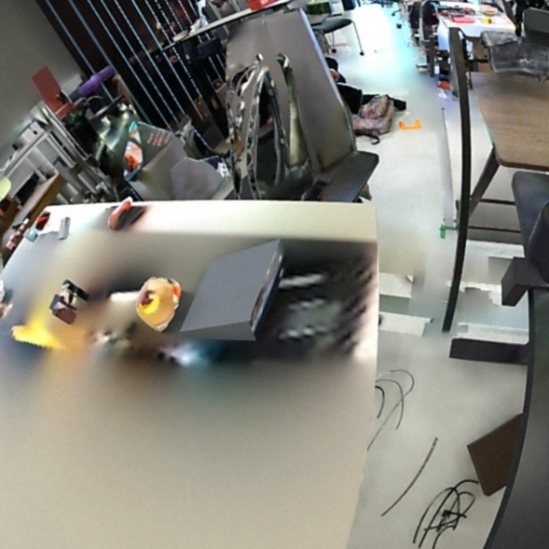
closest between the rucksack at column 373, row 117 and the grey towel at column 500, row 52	the grey towel
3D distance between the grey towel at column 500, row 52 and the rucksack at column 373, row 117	127.5 centimetres
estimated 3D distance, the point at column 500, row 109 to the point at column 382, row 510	117.1 centimetres
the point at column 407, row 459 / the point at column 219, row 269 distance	92.0 centimetres
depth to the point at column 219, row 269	28.0 centimetres
